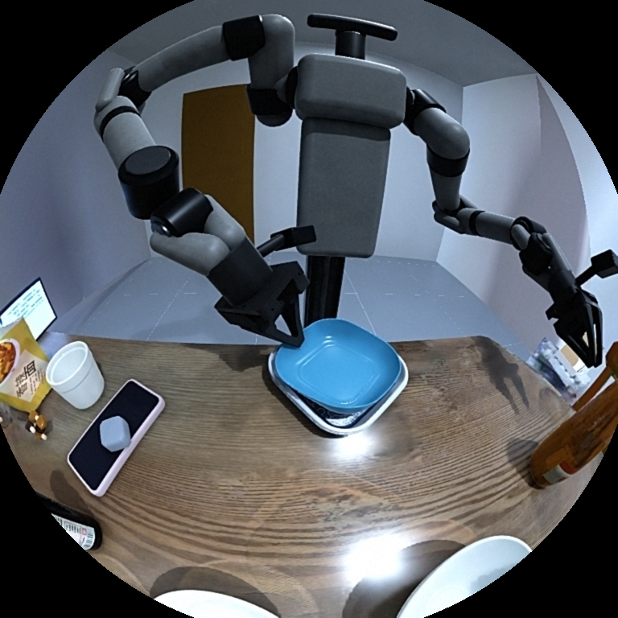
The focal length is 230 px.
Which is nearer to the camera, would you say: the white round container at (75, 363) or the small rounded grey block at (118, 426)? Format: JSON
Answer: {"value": "small rounded grey block"}
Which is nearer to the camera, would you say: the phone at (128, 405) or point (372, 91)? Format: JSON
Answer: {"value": "phone at (128, 405)"}
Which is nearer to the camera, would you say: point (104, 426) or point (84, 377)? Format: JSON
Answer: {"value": "point (104, 426)"}
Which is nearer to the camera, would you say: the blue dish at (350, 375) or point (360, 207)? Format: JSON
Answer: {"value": "blue dish at (350, 375)"}
